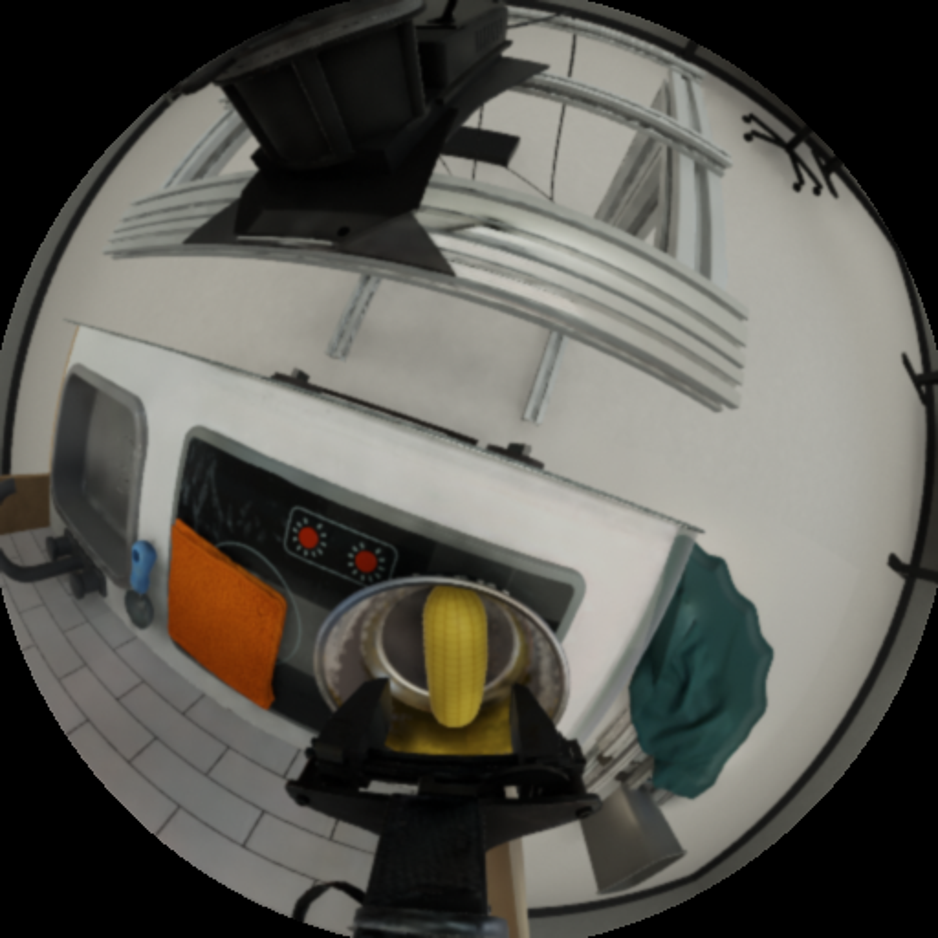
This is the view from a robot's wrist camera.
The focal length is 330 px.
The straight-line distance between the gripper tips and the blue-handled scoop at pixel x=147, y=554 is twenty-four centimetres.
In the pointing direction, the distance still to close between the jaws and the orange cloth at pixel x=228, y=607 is four centimetres.
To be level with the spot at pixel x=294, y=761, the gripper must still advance four centimetres.
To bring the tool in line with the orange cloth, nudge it left.
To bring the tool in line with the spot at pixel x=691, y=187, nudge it right.
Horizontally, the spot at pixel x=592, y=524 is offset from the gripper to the right.
